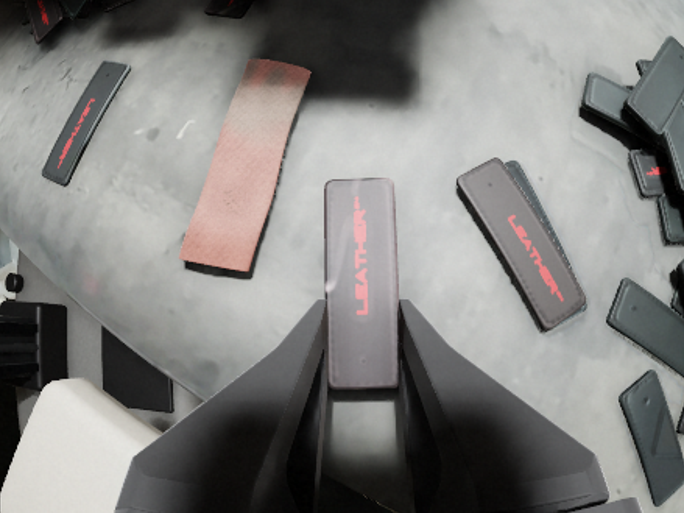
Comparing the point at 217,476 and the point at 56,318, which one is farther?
the point at 56,318

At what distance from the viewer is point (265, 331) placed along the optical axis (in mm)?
140

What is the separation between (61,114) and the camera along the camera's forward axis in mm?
163

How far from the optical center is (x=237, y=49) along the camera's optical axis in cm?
16.1

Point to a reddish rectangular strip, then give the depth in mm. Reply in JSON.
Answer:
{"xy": [256, 108], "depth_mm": 147}

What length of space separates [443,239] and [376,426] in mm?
71

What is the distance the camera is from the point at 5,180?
0.159 meters

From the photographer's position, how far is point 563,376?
0.428 feet

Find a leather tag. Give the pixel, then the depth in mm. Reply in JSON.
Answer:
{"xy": [346, 281], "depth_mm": 119}

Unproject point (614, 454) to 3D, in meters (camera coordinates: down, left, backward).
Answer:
(0.081, -0.110, -0.123)

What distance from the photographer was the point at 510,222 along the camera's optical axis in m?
0.136

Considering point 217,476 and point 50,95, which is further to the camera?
point 50,95

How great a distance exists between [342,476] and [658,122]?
19.0 cm

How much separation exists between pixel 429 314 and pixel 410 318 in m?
0.044

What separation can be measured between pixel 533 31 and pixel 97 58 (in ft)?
0.723

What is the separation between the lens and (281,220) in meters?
0.146

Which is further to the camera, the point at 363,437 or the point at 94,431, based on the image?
the point at 94,431

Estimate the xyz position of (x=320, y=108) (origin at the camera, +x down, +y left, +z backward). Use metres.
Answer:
(-0.059, 0.009, -0.153)

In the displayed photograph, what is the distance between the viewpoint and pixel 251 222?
14.0cm
